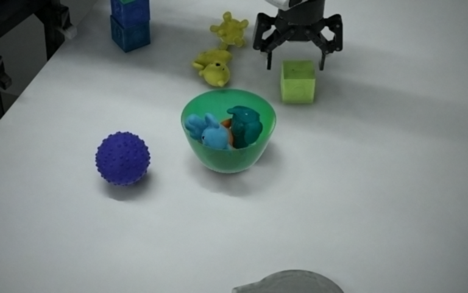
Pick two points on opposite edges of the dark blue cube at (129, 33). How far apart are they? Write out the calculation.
True span ≈ 7.5 cm
Edge pixels: (111, 34), (149, 32)
Span in pixels = sqrt((149 - 111)^2 + (34 - 32)^2) = 38 px
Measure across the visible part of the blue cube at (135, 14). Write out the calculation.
True span ≈ 7.3 cm
Edge pixels: (111, 14), (149, 14)
Span in pixels = 149 - 111 = 38 px
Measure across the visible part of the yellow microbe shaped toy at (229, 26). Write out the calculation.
True span ≈ 6.5 cm
Edge pixels: (223, 14), (240, 46)
Span in pixels = sqrt((240 - 223)^2 + (46 - 14)^2) = 36 px
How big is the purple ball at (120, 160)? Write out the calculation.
True span ≈ 8.2 cm
Edge pixels: (106, 179), (139, 138)
Span in pixels = sqrt((139 - 106)^2 + (179 - 138)^2) = 53 px
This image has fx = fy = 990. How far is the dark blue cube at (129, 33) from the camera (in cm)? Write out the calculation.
Distance = focal length * true span / span in pixels = 990 * 7.5 / 38 = 195.4 cm
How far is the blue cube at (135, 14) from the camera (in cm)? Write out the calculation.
Distance = focal length * true span / span in pixels = 990 * 7.3 / 38 = 190.2 cm
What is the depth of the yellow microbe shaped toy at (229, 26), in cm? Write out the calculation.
Distance = focal length * true span / span in pixels = 990 * 6.5 / 36 = 178.8 cm
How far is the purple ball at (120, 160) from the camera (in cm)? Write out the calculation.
Distance = focal length * true span / span in pixels = 990 * 8.2 / 53 = 153.2 cm
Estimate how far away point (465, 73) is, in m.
1.799
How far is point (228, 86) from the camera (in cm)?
176.2
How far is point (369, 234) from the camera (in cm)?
150.1
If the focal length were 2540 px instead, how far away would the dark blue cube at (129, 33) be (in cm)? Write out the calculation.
Distance = focal length * true span / span in pixels = 2540 * 7.5 / 38 = 501.3 cm
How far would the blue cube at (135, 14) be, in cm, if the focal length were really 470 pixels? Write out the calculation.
Distance = focal length * true span / span in pixels = 470 * 7.3 / 38 = 90.3 cm
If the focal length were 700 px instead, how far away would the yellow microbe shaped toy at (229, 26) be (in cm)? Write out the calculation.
Distance = focal length * true span / span in pixels = 700 * 6.5 / 36 = 126.4 cm
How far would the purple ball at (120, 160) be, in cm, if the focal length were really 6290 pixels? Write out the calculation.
Distance = focal length * true span / span in pixels = 6290 * 8.2 / 53 = 973.2 cm
